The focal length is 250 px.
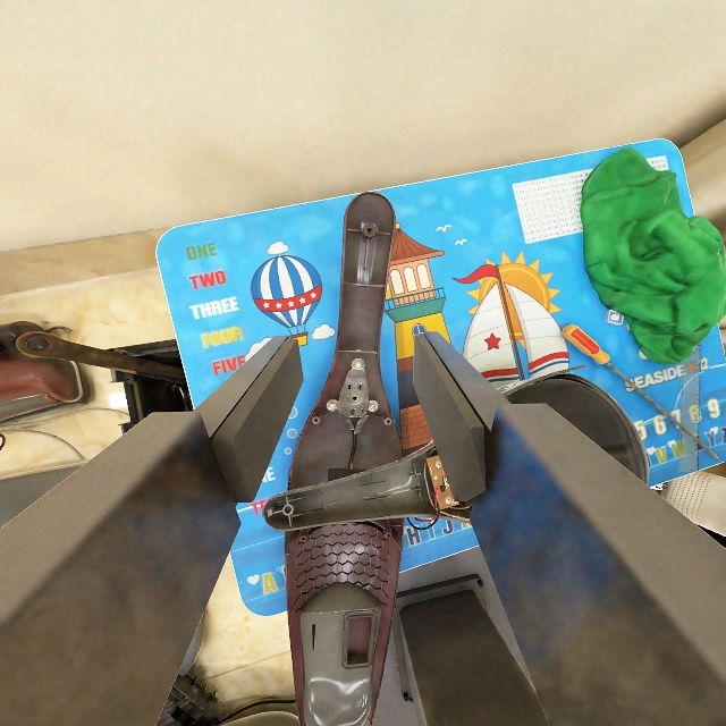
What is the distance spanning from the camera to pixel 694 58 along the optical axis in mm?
298

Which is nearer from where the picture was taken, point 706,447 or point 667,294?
point 667,294

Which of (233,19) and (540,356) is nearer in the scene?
(233,19)

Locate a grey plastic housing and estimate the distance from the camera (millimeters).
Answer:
[383, 488], 201 millimeters

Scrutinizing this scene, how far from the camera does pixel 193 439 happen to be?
3.3 cm

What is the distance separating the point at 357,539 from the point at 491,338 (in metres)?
0.255

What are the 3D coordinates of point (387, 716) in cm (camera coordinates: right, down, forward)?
(4.8, 69.4, 50.0)

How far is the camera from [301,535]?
219 millimetres

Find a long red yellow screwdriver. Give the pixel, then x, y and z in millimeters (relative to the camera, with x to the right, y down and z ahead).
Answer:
(590, 347), at (248, -17, 278)

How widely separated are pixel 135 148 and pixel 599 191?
49.2cm

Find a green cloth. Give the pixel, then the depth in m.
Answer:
(661, 292), 0.263 m

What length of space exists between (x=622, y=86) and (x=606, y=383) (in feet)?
1.209

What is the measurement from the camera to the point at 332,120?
0.908ft

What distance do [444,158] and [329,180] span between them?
170 mm

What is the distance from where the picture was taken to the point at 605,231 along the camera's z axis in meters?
0.277

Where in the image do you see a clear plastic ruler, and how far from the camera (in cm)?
[687, 376], 30.6 cm

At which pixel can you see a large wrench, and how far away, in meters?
(169,371), 0.403 meters

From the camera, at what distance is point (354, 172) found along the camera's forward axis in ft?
1.182

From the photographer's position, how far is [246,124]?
26.0 centimetres

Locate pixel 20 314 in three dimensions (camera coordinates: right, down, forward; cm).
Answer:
(-62.5, -8.8, 46.5)

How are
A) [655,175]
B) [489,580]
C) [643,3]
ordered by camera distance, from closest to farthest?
1. [643,3]
2. [655,175]
3. [489,580]

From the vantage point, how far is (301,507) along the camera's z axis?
8.30 inches
